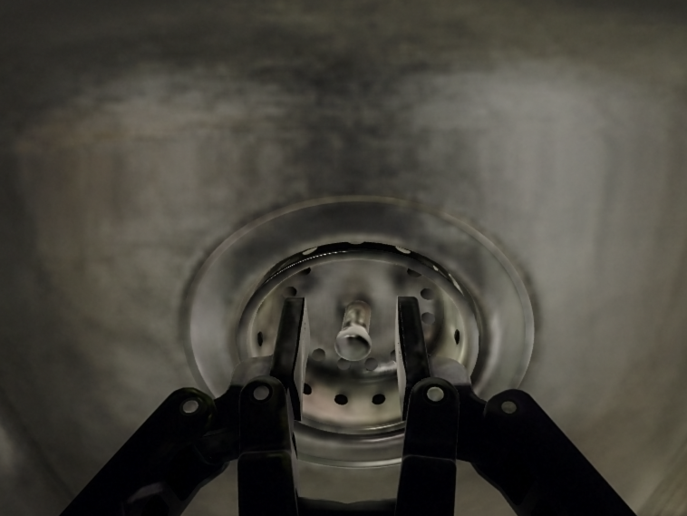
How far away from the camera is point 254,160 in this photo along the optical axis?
11.5 centimetres

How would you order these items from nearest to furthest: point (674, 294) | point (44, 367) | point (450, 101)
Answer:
1. point (450, 101)
2. point (674, 294)
3. point (44, 367)

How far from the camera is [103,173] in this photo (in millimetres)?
117

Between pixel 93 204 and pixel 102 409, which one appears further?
pixel 102 409

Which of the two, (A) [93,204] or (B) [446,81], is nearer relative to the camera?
(B) [446,81]

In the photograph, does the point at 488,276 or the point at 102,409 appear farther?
the point at 102,409

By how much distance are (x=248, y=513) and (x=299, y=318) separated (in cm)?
6.8

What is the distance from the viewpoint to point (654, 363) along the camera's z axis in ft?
0.48

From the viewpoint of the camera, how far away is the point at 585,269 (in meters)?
0.13

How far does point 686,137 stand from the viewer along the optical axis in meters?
0.10

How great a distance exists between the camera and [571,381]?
0.15 m

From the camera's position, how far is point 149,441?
0.10 meters

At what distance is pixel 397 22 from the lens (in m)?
0.09

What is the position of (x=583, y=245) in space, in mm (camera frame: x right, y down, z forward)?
(71, -3, 124)

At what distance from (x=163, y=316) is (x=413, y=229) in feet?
0.28

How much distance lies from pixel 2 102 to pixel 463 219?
13.6cm

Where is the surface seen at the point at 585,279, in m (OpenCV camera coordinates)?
(0.075, 0.008, 0.130)

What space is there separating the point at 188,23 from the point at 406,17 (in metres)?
0.05

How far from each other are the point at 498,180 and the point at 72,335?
15.2cm

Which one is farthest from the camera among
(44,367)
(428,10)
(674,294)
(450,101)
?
(44,367)

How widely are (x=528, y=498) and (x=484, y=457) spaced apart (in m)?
0.02

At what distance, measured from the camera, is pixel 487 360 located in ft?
0.49

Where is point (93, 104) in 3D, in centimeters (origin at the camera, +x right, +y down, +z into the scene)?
(-6.6, -3.9, 10.5)
